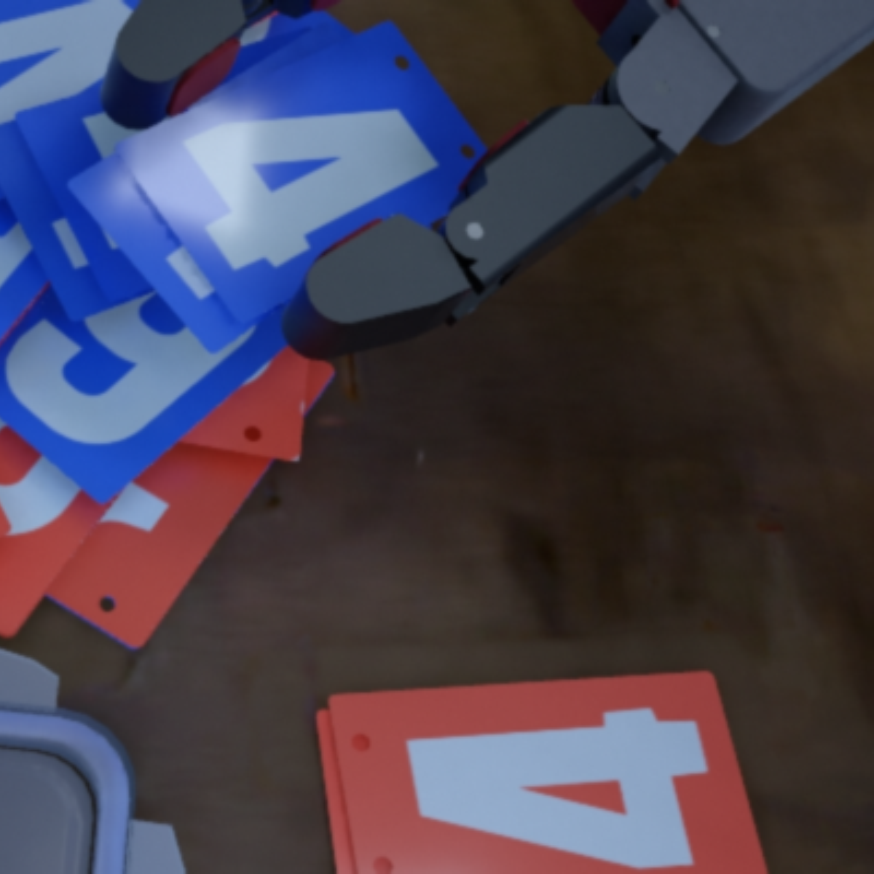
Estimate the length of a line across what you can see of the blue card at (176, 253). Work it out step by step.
True size: about 7.9 cm
Edge pixels: (89, 167), (251, 328)
Size in the image = sqrt((251 - 89)^2 + (328 - 167)^2) = 228 px
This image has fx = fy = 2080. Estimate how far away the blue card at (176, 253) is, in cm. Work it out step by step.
Distance from the camera = focal length * true size / size in the image = 2080 * 7.9 / 228 = 72.1 cm
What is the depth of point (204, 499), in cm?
73.3
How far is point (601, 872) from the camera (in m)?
0.684
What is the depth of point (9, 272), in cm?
73.8
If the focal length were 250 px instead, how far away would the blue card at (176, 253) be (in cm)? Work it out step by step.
Distance from the camera = focal length * true size / size in the image = 250 * 7.9 / 228 = 8.7 cm
